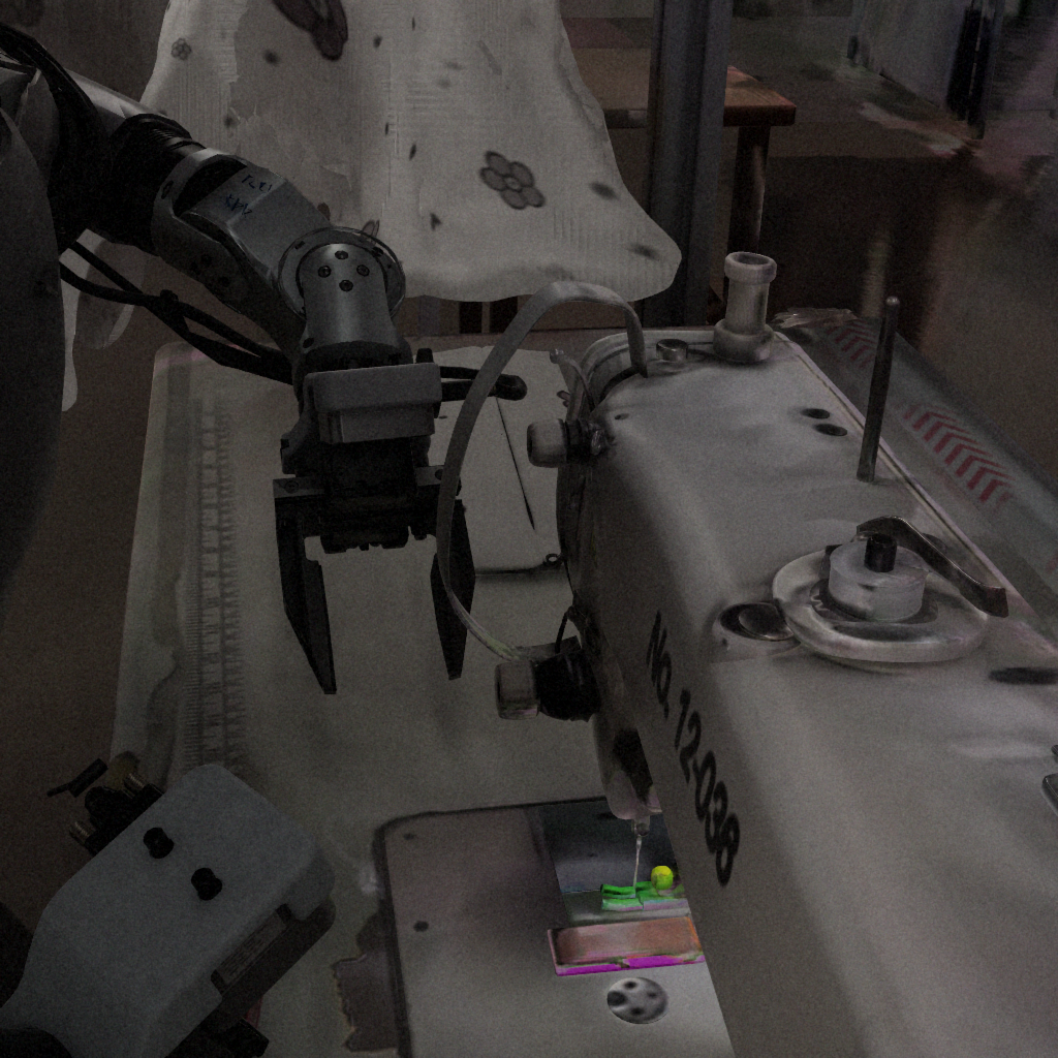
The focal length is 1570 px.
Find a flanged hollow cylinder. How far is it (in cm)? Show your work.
Location: (755, 275)
Edge pixels: (741, 360), (753, 253)
Span in pixels = √((753 − 741)² + (360 − 253)²) = 108 px
Actual span ≈ 3.3 cm
Depth = focal length × actual span ÷ span in pixels = 1570 × 3.3 ÷ 108 = 48.0 cm
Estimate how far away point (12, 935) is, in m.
0.754
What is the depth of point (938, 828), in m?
0.283
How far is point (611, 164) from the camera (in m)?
1.131
